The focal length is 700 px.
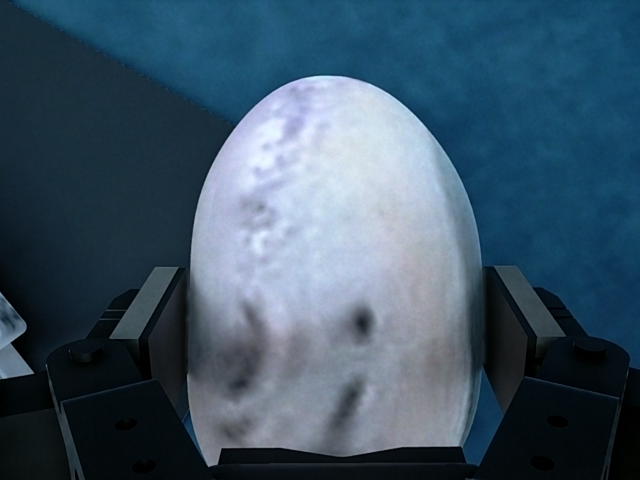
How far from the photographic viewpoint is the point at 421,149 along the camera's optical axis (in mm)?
142

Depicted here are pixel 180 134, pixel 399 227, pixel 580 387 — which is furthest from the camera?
pixel 180 134

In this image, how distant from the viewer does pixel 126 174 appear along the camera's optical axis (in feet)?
0.69

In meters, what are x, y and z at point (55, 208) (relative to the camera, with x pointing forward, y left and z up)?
(0.210, 0.078, 0.009)

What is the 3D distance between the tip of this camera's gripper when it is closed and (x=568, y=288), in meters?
0.09

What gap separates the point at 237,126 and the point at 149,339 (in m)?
0.05

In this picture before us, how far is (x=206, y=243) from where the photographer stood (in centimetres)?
14.1

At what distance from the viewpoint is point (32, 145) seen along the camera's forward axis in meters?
0.21

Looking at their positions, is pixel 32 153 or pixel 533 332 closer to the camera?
pixel 533 332

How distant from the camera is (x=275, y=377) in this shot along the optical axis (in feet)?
0.44

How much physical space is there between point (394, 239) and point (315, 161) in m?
0.02

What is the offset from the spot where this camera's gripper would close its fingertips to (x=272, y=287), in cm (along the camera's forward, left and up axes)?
(-2.4, 1.3, 0.6)

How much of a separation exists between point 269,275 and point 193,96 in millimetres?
100

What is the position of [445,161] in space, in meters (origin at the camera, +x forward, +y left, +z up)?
(0.146, -0.026, 0.016)

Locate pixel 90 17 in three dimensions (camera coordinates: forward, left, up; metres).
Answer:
(0.215, 0.070, 0.068)

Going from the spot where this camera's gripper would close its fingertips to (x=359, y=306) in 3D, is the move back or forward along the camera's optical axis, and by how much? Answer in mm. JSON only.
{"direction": "back", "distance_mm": 25}

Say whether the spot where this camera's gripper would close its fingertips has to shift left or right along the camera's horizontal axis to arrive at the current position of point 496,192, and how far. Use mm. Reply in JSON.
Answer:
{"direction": "right", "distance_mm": 50}

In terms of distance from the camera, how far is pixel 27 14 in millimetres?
212

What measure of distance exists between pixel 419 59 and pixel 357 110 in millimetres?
80

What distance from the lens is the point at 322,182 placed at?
0.441 ft

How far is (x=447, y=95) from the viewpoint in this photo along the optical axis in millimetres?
213

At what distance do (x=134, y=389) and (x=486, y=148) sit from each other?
0.494 feet

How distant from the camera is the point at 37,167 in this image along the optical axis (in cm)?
21.0

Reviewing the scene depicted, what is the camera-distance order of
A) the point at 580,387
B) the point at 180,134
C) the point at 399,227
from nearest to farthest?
the point at 580,387
the point at 399,227
the point at 180,134

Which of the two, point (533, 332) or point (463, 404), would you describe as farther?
point (463, 404)

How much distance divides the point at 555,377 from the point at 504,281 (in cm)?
4.0
